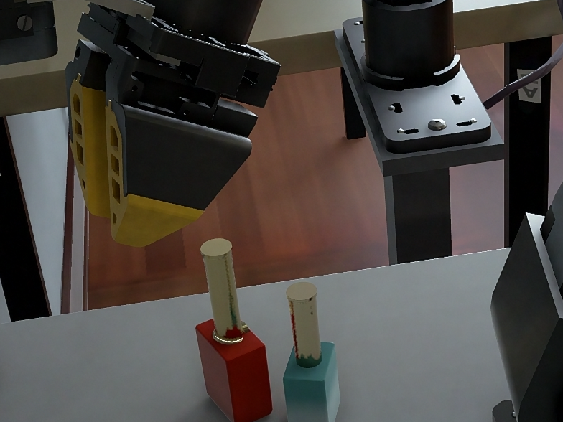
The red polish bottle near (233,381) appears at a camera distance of 25.4 inches.
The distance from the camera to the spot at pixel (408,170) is 33.7 inches.
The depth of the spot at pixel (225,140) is 21.7 inches.
